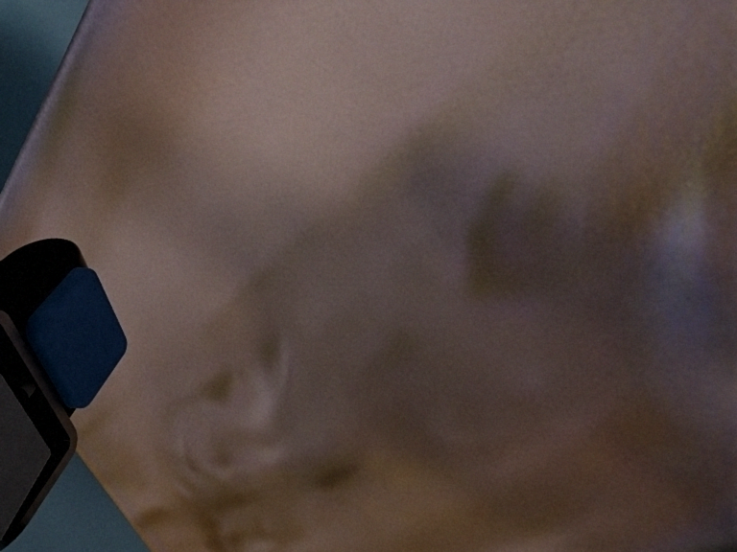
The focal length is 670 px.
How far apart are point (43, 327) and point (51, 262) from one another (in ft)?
0.053

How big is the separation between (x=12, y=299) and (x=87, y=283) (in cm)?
1.2

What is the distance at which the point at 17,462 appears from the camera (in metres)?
0.109

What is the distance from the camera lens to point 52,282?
117 millimetres

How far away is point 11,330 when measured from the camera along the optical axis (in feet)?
0.352

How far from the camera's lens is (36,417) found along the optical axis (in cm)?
12.0

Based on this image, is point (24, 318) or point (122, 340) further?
point (122, 340)

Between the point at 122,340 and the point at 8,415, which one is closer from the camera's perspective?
the point at 8,415

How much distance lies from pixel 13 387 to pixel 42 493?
0.020 m

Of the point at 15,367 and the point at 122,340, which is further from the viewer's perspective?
the point at 122,340

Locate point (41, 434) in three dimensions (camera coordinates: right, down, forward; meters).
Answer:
(-0.061, 0.029, 0.123)

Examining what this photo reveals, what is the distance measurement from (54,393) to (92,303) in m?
0.017

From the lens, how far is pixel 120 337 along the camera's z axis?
5.16 inches

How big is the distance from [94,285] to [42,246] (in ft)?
0.045

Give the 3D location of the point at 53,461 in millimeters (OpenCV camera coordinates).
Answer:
(-57, 33, 120)

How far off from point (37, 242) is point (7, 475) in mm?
44

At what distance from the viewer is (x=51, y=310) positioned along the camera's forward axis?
112mm

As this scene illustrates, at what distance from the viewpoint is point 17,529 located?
0.363ft

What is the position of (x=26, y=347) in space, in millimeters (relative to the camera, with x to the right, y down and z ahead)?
(-57, 12, 111)

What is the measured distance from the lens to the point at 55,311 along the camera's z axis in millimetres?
113

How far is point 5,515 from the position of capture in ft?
0.348
